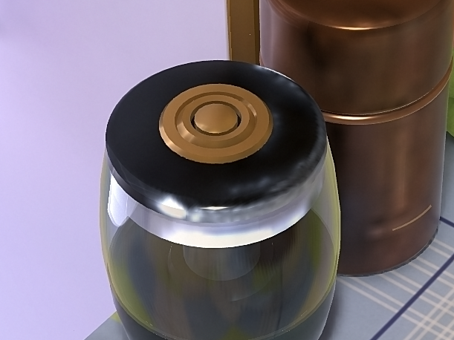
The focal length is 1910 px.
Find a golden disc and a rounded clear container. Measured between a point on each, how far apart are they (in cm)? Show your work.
Golden disc: pixel (221, 127), depth ≈ 96.5 cm
Rounded clear container: pixel (181, 276), depth ≈ 97.0 cm
Gap in the image plane ≈ 7.8 cm
Depth gap = 97.0 - 96.5 = 0.5 cm
Distance = √(gap in the image plane² + depth gap²) = √(7.8² + 0.5²) = 7.8 cm
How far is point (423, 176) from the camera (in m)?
1.087
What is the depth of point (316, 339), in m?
1.060
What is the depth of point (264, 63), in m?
1.046
